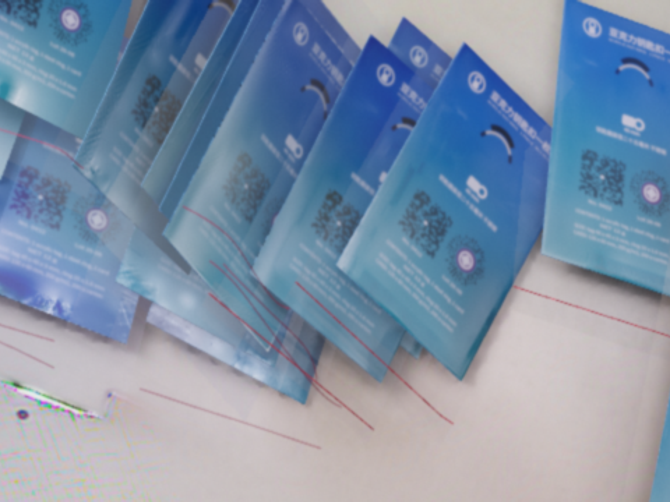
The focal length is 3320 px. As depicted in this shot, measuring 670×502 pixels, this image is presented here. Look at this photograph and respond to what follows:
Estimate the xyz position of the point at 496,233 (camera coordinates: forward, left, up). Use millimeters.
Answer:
(1479, -72, 8)

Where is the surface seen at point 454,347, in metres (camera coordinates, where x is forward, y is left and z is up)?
(1.451, -0.052, -0.042)

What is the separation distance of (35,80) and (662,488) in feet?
1.095

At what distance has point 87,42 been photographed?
1.402 metres

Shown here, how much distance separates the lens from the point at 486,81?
149.4 centimetres

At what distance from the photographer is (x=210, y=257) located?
1.381 m

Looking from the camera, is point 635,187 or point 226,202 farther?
point 635,187

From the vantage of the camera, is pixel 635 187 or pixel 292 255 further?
pixel 635 187

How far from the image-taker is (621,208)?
1.512 metres

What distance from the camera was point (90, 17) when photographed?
4.612 feet

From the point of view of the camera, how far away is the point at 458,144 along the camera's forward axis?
147.6 centimetres

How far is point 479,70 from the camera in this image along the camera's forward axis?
4.898 ft

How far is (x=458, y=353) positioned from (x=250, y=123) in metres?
0.142

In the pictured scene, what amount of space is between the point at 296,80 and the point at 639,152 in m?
0.189

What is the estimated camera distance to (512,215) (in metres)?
1.487

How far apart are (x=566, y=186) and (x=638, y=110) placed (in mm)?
62
